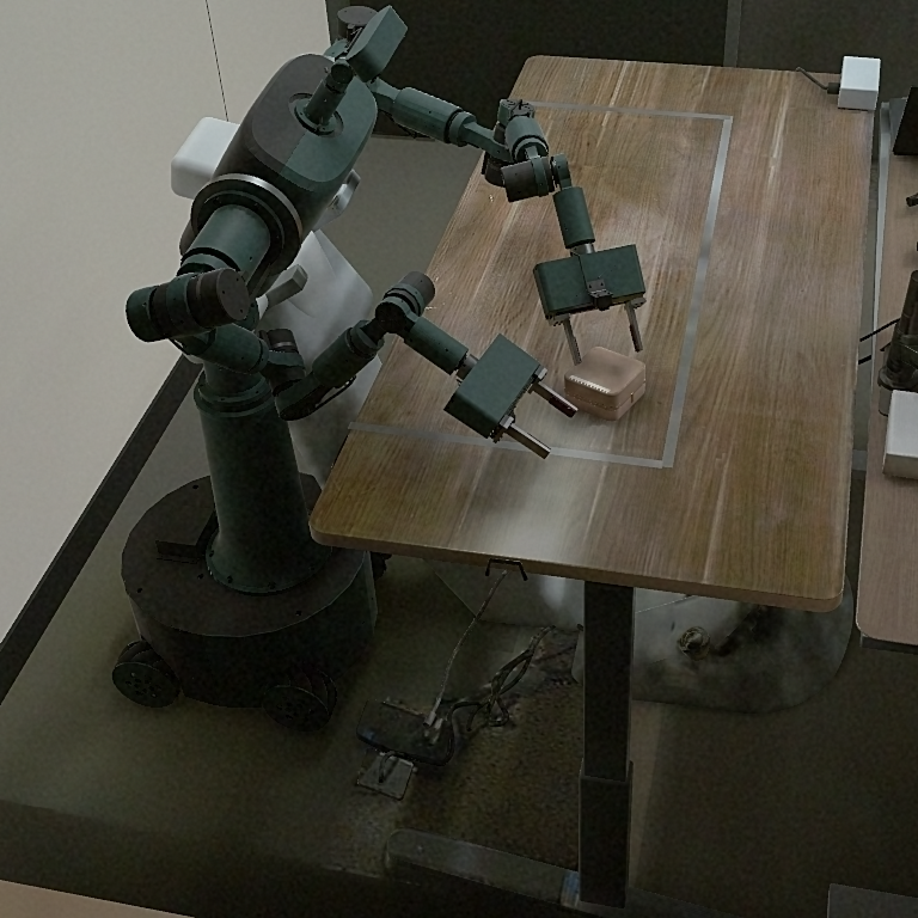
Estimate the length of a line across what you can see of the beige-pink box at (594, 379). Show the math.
True size ≈ 11.9 cm
Edges: (567, 370), (640, 396)
Size in pixels = √((640 − 567)² + (396 − 370)²) = 77 px
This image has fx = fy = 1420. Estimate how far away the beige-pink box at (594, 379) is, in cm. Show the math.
Distance = focal length × true size / size in pixels = 1420 × 11.9 / 77 = 219.5 cm
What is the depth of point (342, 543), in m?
1.97
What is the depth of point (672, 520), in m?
1.95
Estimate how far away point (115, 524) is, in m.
3.29
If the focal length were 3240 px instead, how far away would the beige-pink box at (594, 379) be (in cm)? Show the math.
Distance = focal length × true size / size in pixels = 3240 × 11.9 / 77 = 500.7 cm
